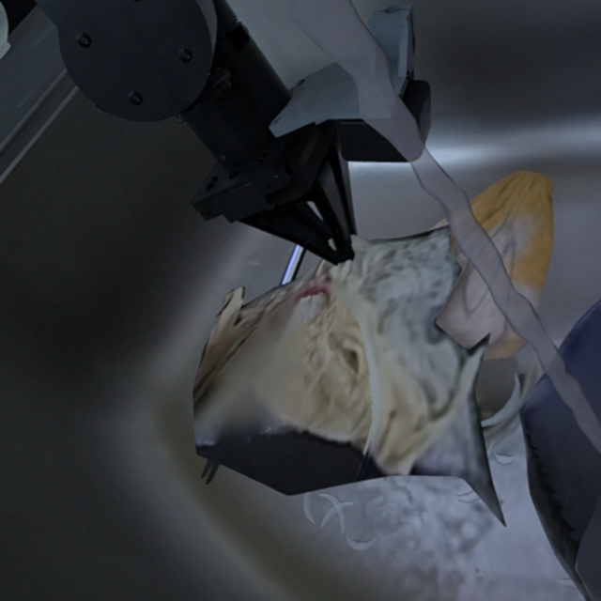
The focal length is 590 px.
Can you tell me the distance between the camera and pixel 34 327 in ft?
1.317

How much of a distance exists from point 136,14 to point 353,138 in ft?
0.383

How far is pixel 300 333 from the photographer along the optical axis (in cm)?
38.5

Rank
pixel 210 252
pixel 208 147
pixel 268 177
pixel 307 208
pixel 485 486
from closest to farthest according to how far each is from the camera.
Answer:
pixel 485 486
pixel 268 177
pixel 208 147
pixel 307 208
pixel 210 252

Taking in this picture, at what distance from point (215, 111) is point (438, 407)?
192 mm

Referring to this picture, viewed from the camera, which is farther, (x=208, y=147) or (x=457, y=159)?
(x=457, y=159)

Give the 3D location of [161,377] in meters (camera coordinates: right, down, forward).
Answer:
(-0.110, 0.061, 0.464)

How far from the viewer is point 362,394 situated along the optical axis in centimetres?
33.1

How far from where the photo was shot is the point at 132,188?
445mm

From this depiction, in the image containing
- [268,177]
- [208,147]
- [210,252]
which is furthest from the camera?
[210,252]

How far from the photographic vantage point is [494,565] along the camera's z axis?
260 millimetres

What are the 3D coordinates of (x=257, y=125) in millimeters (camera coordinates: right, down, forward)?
(-23, -93, 312)

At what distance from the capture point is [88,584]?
21.6 cm

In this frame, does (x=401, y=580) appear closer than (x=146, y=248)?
Yes

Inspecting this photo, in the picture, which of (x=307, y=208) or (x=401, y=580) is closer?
(x=401, y=580)

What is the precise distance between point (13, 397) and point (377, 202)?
11.30 inches

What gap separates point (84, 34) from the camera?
0.217 metres

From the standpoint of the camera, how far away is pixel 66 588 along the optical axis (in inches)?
7.96

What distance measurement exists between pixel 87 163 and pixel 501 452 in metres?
0.334

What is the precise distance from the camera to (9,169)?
1.313ft

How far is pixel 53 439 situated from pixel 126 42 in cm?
22.9

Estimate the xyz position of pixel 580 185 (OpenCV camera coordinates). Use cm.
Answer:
(16.6, -6.8, 34.7)

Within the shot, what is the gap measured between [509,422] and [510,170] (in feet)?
0.562
